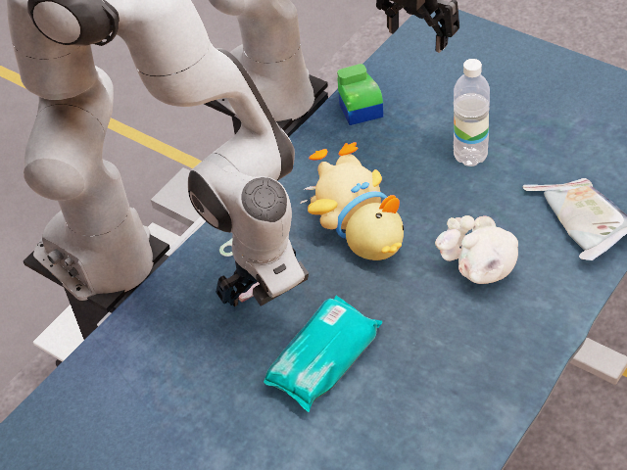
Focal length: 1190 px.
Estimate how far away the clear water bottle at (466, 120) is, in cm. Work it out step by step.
Physical size ≈ 6.2 cm
Edges: (453, 120), (488, 120)
Apparent size = 488 - 453 = 35 px
Depth = focal length · physical size / apparent size = 1190 · 6.2 / 35 = 210.8 cm
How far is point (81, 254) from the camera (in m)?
2.014
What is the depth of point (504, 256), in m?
1.971
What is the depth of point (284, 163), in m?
1.845
